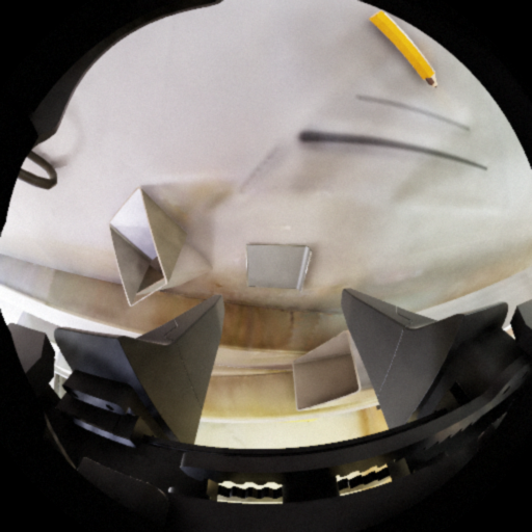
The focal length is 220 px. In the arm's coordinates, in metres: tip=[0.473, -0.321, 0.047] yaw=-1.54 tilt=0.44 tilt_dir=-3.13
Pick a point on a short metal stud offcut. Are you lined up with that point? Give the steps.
Short metal stud offcut: pixel (153, 235)
Spot straight below the gripper: (278, 239)
Gap right in the image ≈ -0.070 m
Gap up in the image ≈ 0.028 m
Image right, in the arm's axes = (cos(yaw), sin(yaw)) = (cos(-1.54), sin(-1.54)) = (0.031, -1.000)
Image up, in the arm's axes = (-sin(yaw), cos(yaw)) = (1.000, 0.031)
Move = gap right × image right + gap up × image up = -0.070 × (0.031, -1.000) + 0.028 × (1.000, 0.031) = (0.026, 0.071) m
Goal = tip + move = (0.473, -0.321) + (0.026, 0.071) = (0.499, -0.250) m
Length of the move = √(0.026² + 0.071²) = 0.076 m
Lined up (within 0.02 m)? 0.076 ≥ 0.02, so no
